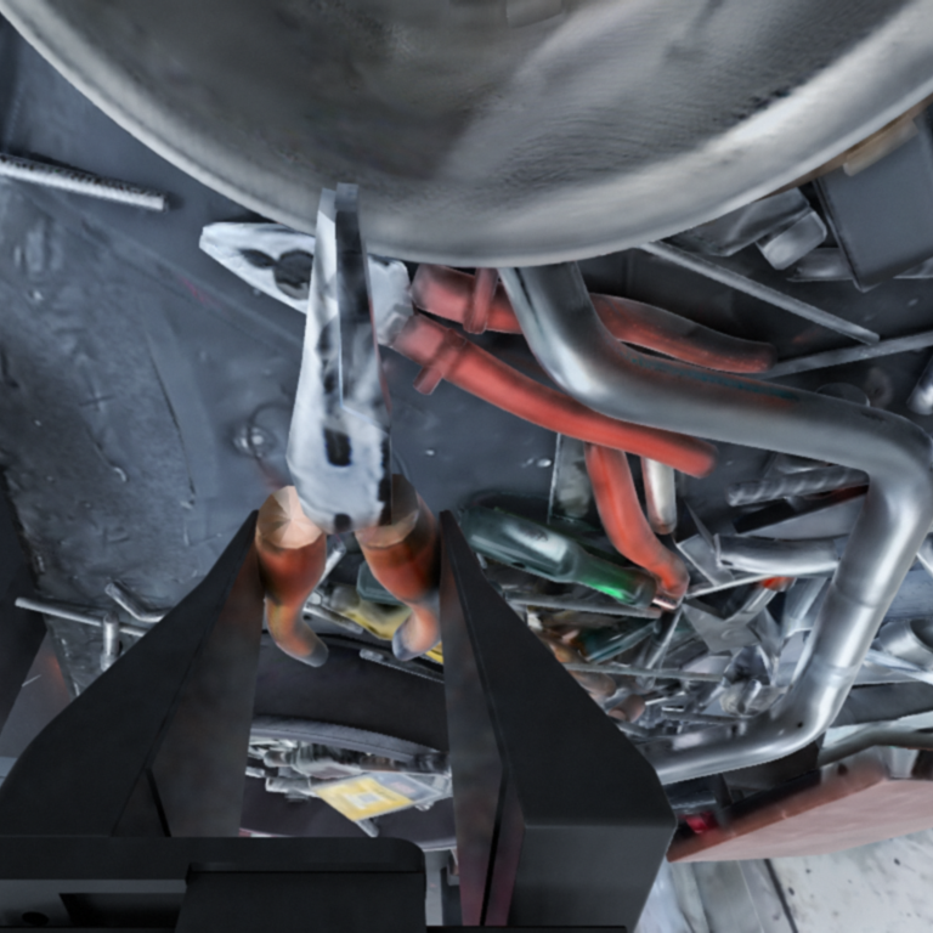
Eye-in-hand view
Q1. How far left or right of the fingertips is the chrome handlebar at (895, 479)?
1: left: 19 centimeters
2: right: 19 centimeters
A1. 2

Q2. What tool-frame translation puts the tip on pixel (165, 199)?
1: left: 6 centimeters; up: 7 centimeters; forward: 8 centimeters
2: left: 6 centimeters; down: 7 centimeters; forward: 8 centimeters
3: right: 6 centimeters; down: 7 centimeters; forward: 8 centimeters
4: right: 6 centimeters; up: 7 centimeters; forward: 8 centimeters
A2. 1

Q3. For pixel (676, 513), what's the left/right correction for the gripper?
1: left: 15 centimeters
2: right: 15 centimeters
A3. 2

Q4. Along the approach vector, what's the offset from the TCP to the chrome handlebar at (895, 479)?
1: 6 centimeters
2: 10 centimeters
A4. 1

